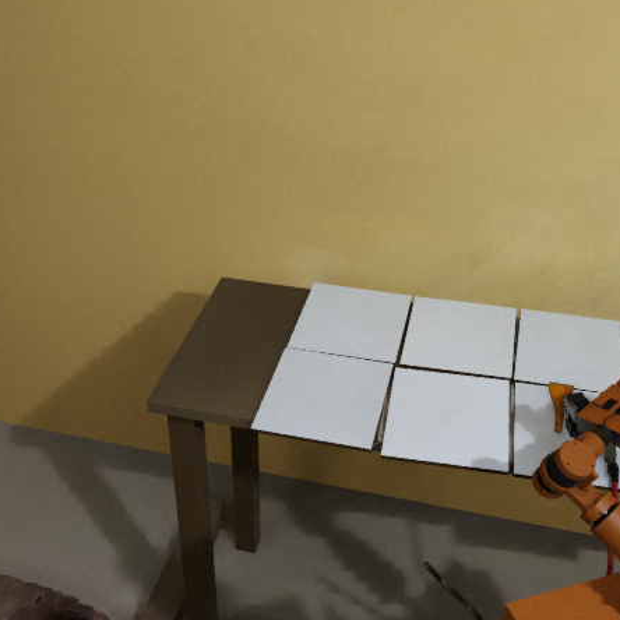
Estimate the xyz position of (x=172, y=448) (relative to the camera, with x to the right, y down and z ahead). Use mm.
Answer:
(-317, 320, 2033)

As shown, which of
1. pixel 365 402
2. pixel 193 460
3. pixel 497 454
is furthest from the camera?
pixel 193 460

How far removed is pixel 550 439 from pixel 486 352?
0.305 meters

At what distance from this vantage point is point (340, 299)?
2.240 m

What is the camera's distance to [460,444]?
71.19 inches

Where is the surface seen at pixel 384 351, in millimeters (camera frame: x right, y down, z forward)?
(173, 96, 2066)

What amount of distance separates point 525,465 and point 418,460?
0.698 ft

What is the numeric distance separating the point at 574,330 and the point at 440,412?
1.552 feet

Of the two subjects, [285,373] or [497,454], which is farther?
[285,373]

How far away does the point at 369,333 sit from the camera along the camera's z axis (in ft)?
6.968

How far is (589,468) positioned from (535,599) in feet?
1.641

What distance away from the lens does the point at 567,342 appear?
6.912 ft

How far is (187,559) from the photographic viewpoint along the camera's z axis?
224.8 centimetres

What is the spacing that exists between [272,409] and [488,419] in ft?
1.492

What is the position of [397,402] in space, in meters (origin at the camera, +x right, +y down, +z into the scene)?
(0.188, 0.201, 1.913)

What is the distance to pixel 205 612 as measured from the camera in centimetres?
235.8

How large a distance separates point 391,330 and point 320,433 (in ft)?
1.342

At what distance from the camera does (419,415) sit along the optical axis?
188.1 cm

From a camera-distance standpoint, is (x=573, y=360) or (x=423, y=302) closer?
(x=573, y=360)

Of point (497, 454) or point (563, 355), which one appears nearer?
point (497, 454)

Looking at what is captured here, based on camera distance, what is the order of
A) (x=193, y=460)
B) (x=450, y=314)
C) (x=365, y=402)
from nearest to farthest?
1. (x=365, y=402)
2. (x=193, y=460)
3. (x=450, y=314)

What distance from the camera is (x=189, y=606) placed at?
2362mm

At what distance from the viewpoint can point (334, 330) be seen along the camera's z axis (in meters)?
2.130
